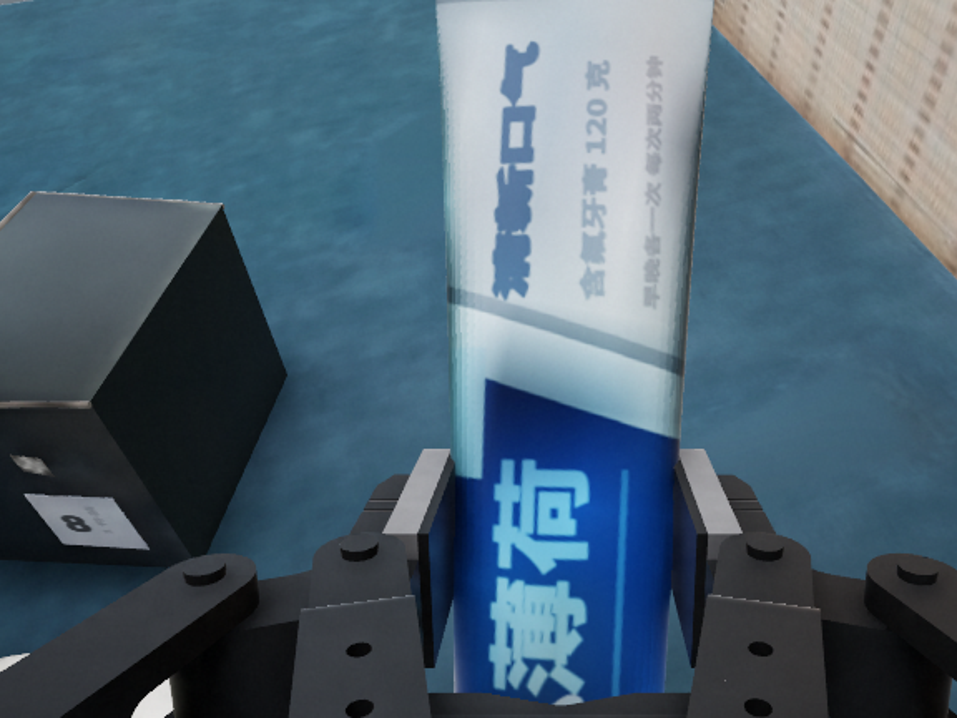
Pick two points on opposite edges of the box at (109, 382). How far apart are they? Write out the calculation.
Actual size: about 14.4 cm
Edge pixels: (101, 565), (118, 196)
Apparent size = sqrt((118 - 101)^2 + (565 - 196)^2) = 369 px
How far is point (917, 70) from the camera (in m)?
0.48
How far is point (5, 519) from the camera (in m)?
0.31
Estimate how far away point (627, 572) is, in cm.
13.6
